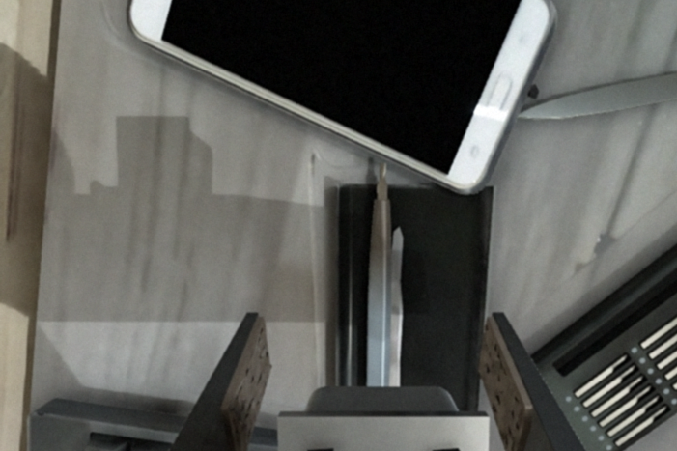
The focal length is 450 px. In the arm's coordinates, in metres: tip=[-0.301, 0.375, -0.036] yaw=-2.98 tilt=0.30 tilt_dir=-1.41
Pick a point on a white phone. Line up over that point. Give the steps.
White phone: at (419, 23)
Spot straight below the gripper: (374, 320)
Error right in the picture ≈ 0.017 m
Error up in the picture ≈ 0.116 m
Picture right, in the arm's axes = (cos(yaw), sin(yaw)) = (cos(-2.98), sin(-2.98)) = (-0.987, -0.161)
Picture up, in the arm's axes = (-sin(yaw), cos(yaw)) = (0.161, -0.987)
Move = error right * picture right + error up * picture up = 0.017 * (-0.987, -0.161) + 0.116 * (0.161, -0.987) = (0.002, -0.117) m
Goal = tip + move = (-0.301, 0.375) + (0.002, -0.117) = (-0.299, 0.258) m
Distance to move = sqrt(0.002^2 + (-0.117)^2) = 0.117 m
Lined up already (within 0.02 m)? 0.117 >= 0.02, so no
